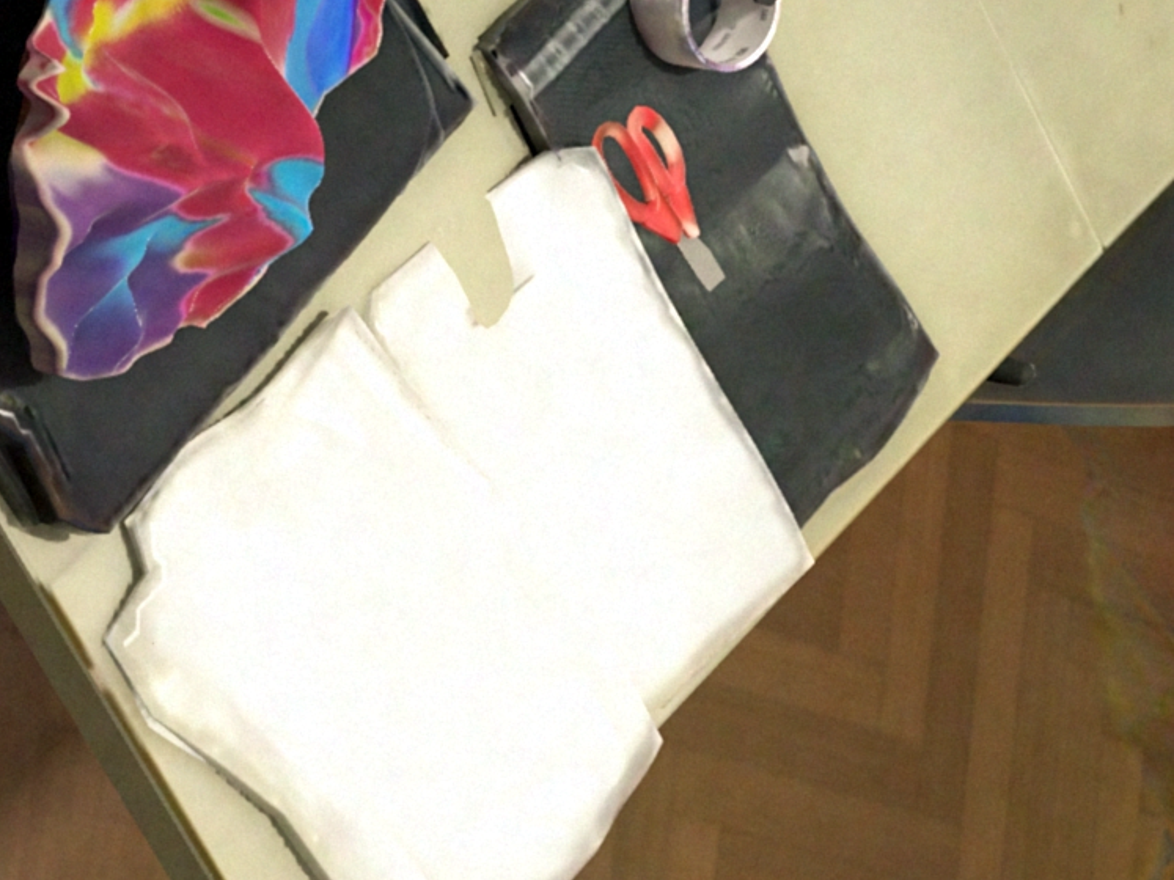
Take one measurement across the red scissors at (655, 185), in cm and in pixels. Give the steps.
Actual span ~ 11.4 cm
Edge pixels: (627, 128), (707, 289)
Span in pixels = sqrt((707 - 627)**2 + (289 - 128)**2) = 180 px
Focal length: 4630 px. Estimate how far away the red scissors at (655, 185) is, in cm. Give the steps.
Depth = focal length * actual span / span in pixels = 4630 * 11.4 / 180 = 293.2 cm
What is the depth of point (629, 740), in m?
2.731
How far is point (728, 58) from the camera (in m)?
2.820
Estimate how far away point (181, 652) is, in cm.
254.1
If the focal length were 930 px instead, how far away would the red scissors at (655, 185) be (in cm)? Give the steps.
Depth = focal length * actual span / span in pixels = 930 * 11.4 / 180 = 58.9 cm
